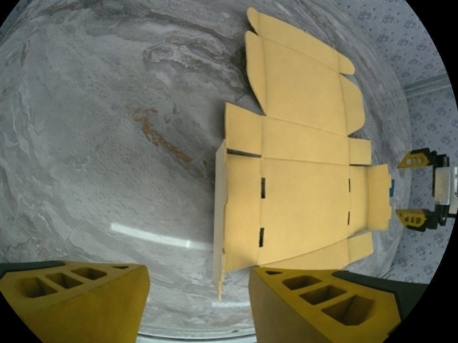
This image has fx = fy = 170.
Question: Under 36 cm from my fingertips to the yellow unfolded box at pixel (307, 86)?
[A] No
[B] Yes
Answer: B

Question: I wonder which is closer to the gripper fingertips, the spot at pixel (213, 203) or the spot at pixel (288, 251).
[A] the spot at pixel (213, 203)
[B] the spot at pixel (288, 251)
Answer: A

